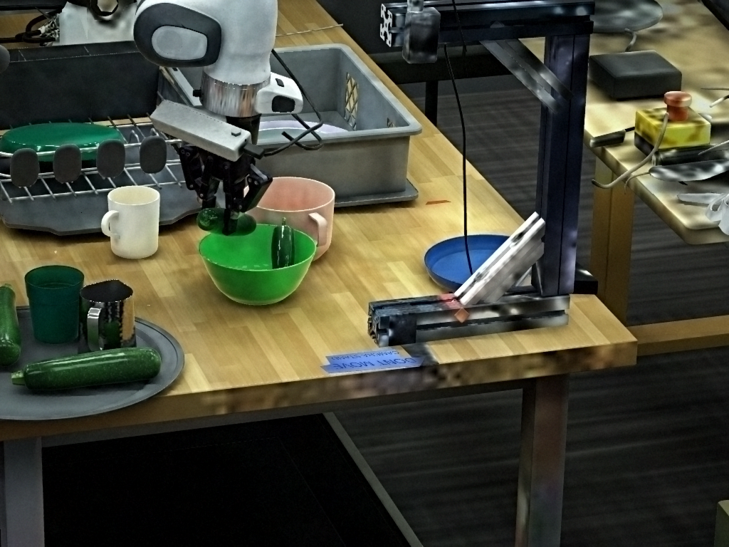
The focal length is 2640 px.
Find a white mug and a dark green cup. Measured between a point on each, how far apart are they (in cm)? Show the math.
White mug: pixel (138, 223), depth ≈ 359.6 cm
Dark green cup: pixel (41, 287), depth ≈ 338.6 cm
Gap in the image plane ≈ 13.7 cm
Depth gap = 359.6 - 338.6 = 21.0 cm
Total distance = sqrt(gap in the image plane^2 + depth gap^2) = sqrt(13.7^2 + 21.0^2) = 25.1 cm
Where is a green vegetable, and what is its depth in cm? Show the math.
Pixel: (58, 370)
Edge pixels: (11, 377), (160, 360)
Span in pixels = sqrt((160 - 11)^2 + (377 - 360)^2) = 150 px
Real span ≈ 18.3 cm
Distance = focal length * real span / span in pixels = 2640 * 18.3 / 150 = 322.1 cm
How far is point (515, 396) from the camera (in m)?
4.888
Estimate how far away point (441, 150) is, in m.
4.030
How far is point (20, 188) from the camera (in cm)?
378.9
